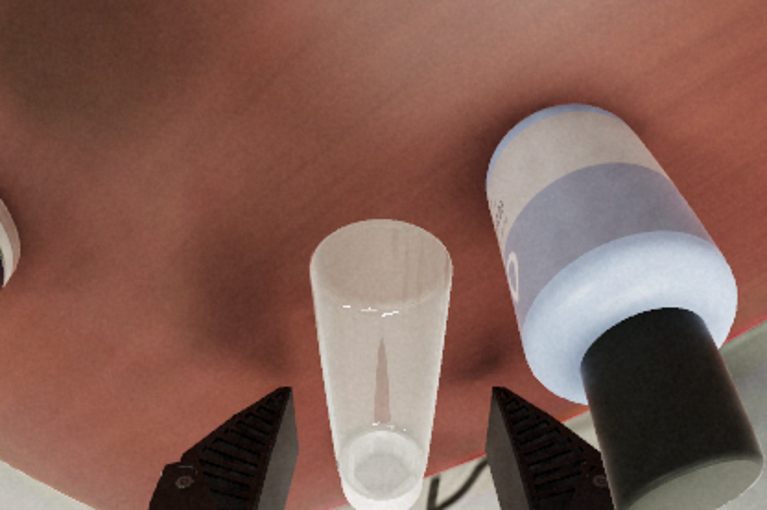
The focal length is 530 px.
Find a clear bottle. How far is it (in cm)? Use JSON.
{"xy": [408, 267], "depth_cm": 13.2}
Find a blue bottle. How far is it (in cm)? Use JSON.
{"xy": [579, 190], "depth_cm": 9.6}
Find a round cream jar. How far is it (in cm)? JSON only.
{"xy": [0, 220], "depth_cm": 13.8}
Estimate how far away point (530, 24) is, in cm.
10.9
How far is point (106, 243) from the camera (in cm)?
15.4
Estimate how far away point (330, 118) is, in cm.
12.7
